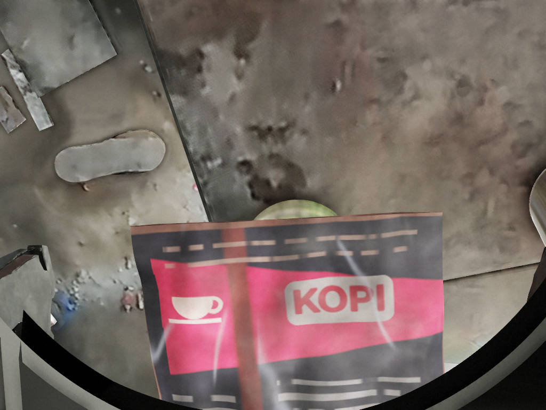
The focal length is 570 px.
pixel <368, 367> distance from lens ... 16.8cm
viewer distance to the grey flip flop at <133, 148> ... 135.9cm
pixel <16, 333> depth ... 9.7cm
